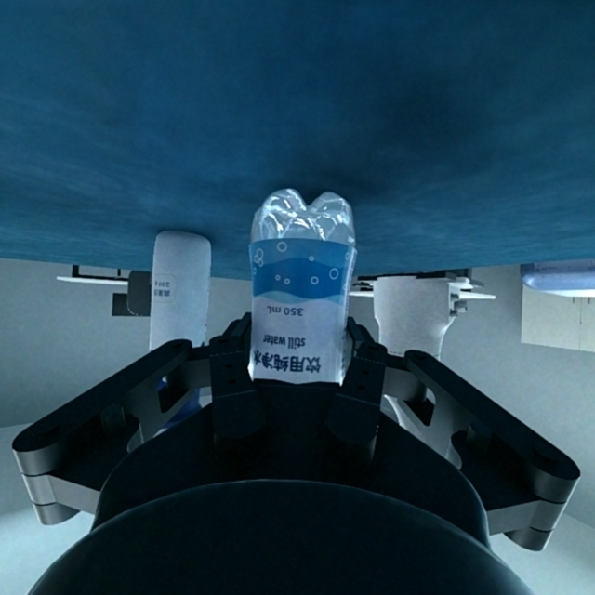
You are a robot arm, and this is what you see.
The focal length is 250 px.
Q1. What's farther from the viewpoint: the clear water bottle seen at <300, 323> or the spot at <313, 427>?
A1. the clear water bottle seen at <300, 323>

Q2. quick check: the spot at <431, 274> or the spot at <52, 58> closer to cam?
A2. the spot at <52, 58>

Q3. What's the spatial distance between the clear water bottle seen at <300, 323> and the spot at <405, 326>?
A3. 38.1cm

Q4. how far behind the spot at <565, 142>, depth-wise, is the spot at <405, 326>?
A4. 36.4cm

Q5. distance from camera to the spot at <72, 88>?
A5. 7.0cm

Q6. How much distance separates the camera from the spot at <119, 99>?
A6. 7.3cm

